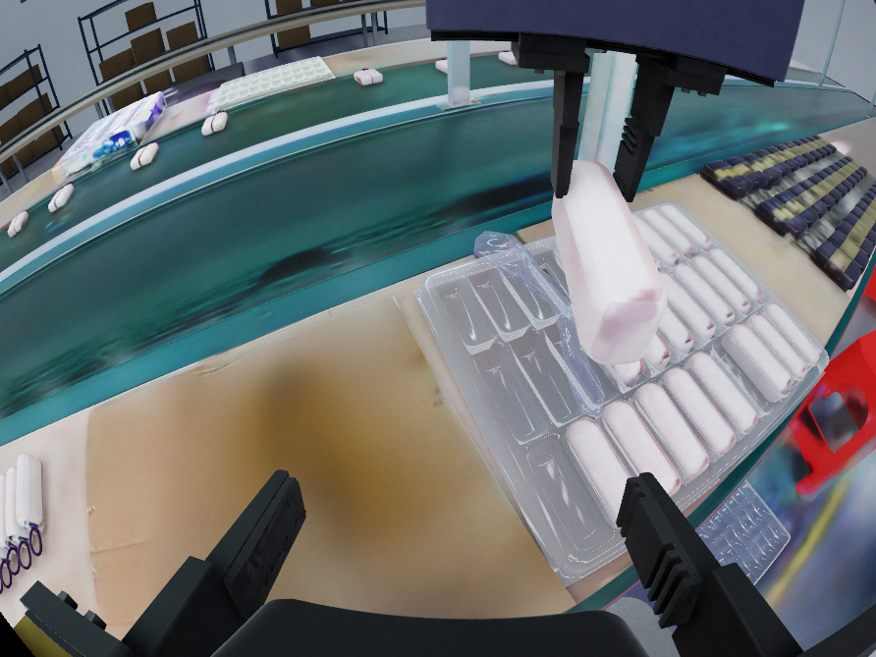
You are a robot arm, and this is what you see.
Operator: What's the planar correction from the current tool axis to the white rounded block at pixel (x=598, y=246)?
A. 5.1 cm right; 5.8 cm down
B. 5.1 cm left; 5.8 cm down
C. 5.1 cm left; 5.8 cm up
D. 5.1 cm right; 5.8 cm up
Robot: D.
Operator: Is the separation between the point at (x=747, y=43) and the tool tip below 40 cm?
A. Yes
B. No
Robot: A.
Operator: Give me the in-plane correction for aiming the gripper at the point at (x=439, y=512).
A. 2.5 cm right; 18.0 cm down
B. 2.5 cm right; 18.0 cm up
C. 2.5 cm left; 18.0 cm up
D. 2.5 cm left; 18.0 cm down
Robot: D.
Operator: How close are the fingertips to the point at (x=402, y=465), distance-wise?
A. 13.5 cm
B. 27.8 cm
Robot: B.
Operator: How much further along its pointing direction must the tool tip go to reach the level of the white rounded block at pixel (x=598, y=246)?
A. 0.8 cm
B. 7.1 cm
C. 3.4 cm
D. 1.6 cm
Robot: B.
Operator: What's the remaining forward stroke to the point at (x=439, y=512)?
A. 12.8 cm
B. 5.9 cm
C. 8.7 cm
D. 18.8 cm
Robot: D.
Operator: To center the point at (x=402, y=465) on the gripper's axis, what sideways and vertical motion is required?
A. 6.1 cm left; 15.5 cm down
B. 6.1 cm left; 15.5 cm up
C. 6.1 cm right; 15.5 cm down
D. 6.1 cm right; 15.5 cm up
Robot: A.
